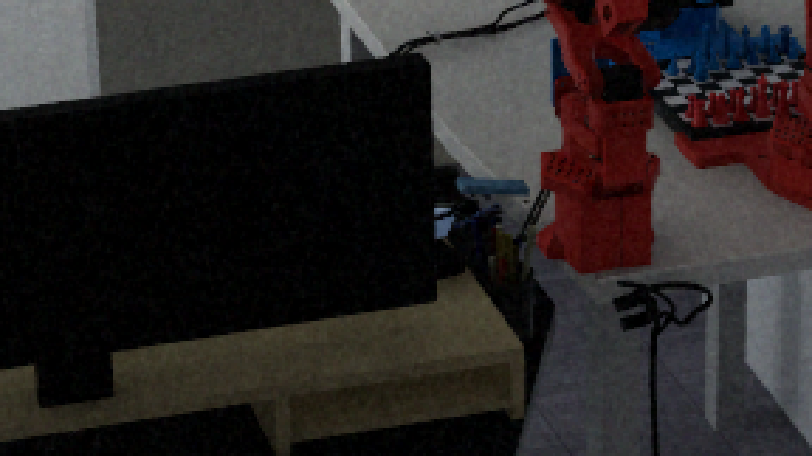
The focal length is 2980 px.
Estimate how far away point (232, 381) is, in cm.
240.6
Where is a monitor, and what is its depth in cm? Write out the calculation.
Position in the image: (190, 220)
Endpoints: (36, 104), (78, 401)
Apparent size = √((78 − 36)² + (401 − 104)²) = 300 px
Physical size ≈ 24.9 cm
Depth = focal length × physical size / apparent size = 2980 × 24.9 / 300 = 247.3 cm
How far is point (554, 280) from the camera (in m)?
4.26
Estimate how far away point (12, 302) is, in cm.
236.5
